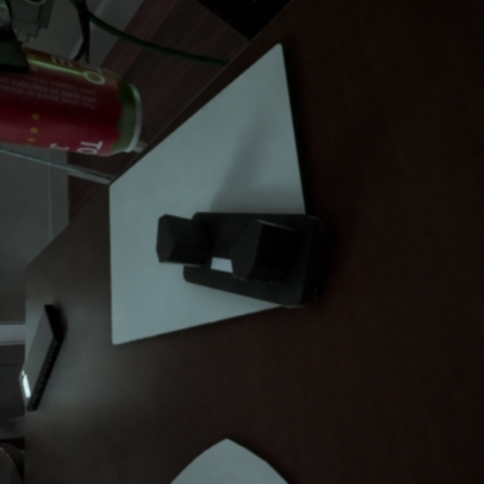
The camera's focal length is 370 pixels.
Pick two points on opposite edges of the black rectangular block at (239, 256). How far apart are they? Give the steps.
Physical size ≈ 6.1 cm
Opposite edges: (238, 294), (241, 213)
Size in pixels = √((241 − 238)² + (294 − 213)²) = 81 px
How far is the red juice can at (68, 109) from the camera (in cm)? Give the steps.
Physical size ≈ 6.4 cm
Opposite edges: (64, 150), (75, 60)
Size in pixels = √((75 − 64)² + (150 − 60)²) = 91 px
Depth = focal length × physical size ÷ size in pixels = 370 × 6.4 ÷ 91 = 26.0 cm
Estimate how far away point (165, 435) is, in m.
0.359
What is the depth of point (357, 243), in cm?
23.5
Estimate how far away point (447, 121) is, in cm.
20.5
